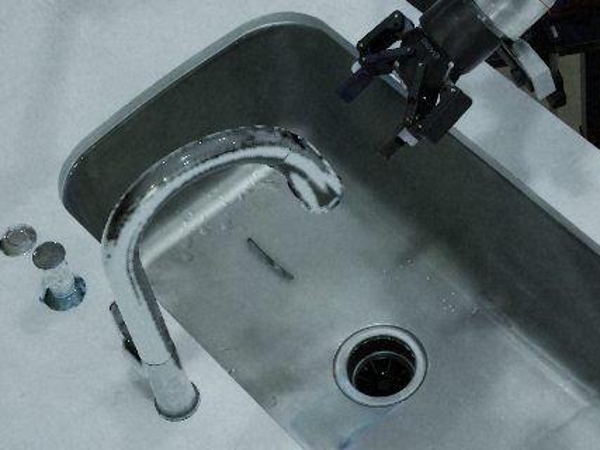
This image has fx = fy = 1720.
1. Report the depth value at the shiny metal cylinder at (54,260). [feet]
6.3 ft
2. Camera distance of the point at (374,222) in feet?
7.5 ft
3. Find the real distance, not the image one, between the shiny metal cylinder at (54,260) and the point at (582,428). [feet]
2.2 ft
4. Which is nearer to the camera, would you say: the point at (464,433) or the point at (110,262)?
the point at (110,262)
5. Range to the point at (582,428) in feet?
6.8 ft
